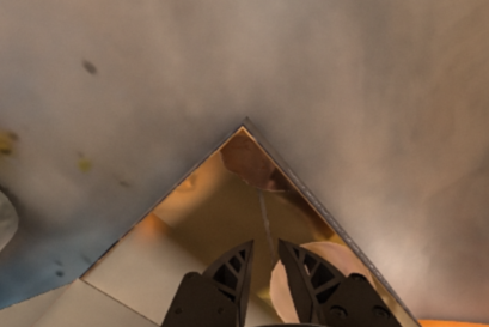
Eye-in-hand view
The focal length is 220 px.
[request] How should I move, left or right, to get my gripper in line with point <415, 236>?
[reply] Right.
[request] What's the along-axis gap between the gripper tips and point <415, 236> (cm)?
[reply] 1.7 cm.
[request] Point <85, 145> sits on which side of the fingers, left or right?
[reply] Left.
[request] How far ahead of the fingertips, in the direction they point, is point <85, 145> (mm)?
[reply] 5 mm.
